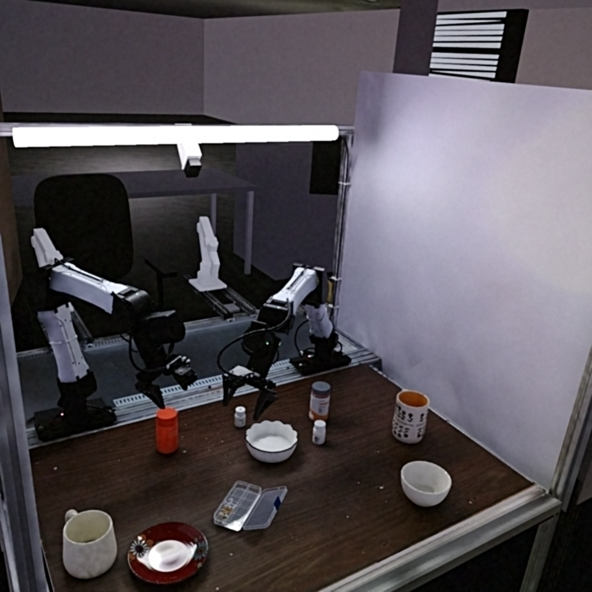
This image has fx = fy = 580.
Q1. Need depth of the white cup seen at column 82, row 549 from the camera. Answer in a sentence.
A1. From the lens, the white cup seen at column 82, row 549 is about 1.08 m away.

Q2. what is distance of the clear plastic pill organizer seen at column 247, row 512 to the camera
Answer in a sentence.
A2. The clear plastic pill organizer seen at column 247, row 512 sits 1.28 m from the camera.

Q3. Estimate the distance between the camera and the white scalloped bowl seen at column 272, row 447. Answer in a sentence.
A3. The white scalloped bowl seen at column 272, row 447 lies at roughly 1.51 m from the camera.

